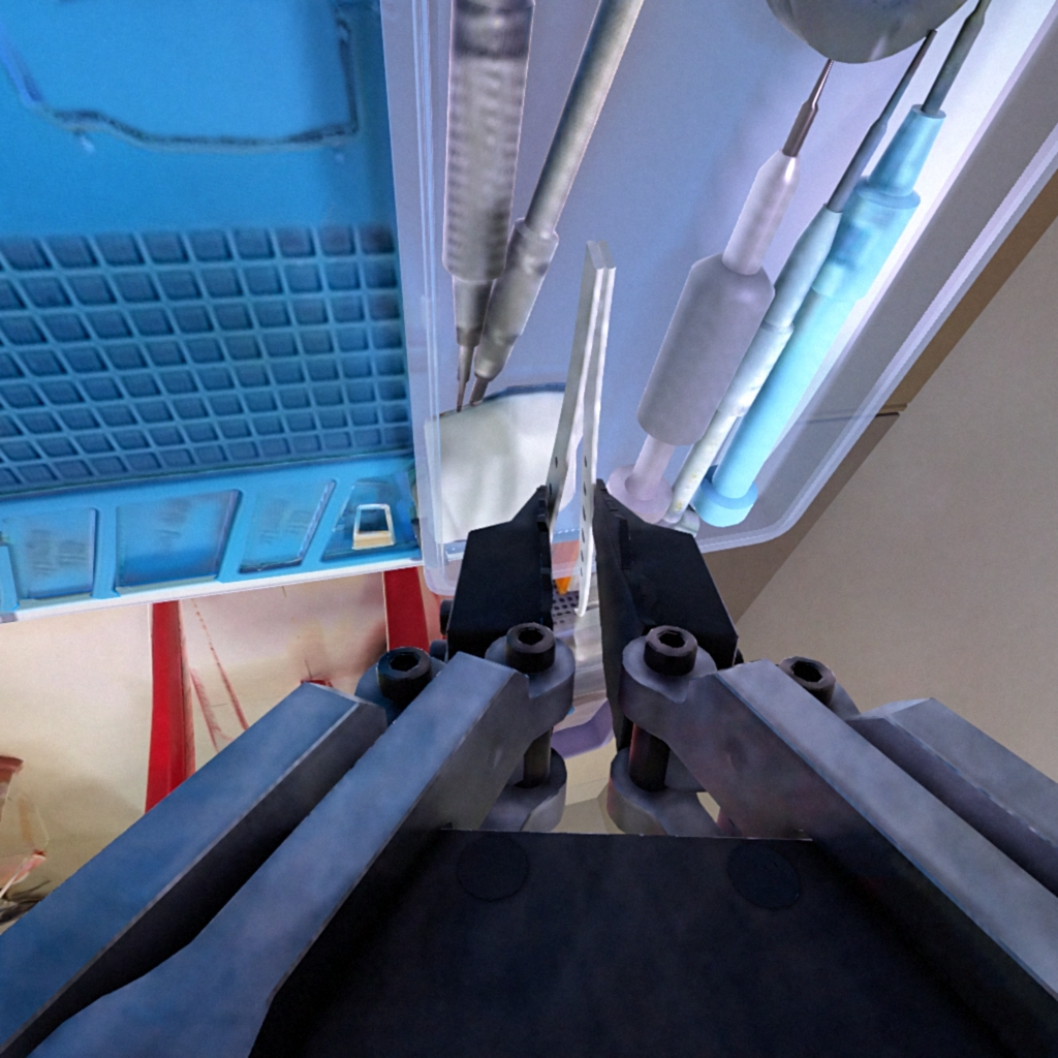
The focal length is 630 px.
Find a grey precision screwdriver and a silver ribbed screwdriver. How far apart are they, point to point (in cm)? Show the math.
Grey precision screwdriver: at (702, 362), depth ≈ 13.6 cm
Silver ribbed screwdriver: at (477, 175), depth ≈ 9.8 cm
Offset across the image ≈ 4.9 cm
Depth offset = 13.6 − 9.8 = 3.8 cm
Total distance = √(offset across the image² + depth offset²) = √(4.9² + 3.8²) = 6.2 cm
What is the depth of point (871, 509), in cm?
100.8
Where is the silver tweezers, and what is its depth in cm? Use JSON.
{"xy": [589, 345], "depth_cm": 9.4}
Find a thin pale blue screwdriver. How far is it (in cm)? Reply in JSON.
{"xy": [817, 249], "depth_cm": 12.5}
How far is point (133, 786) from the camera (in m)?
1.35
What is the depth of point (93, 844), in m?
1.56
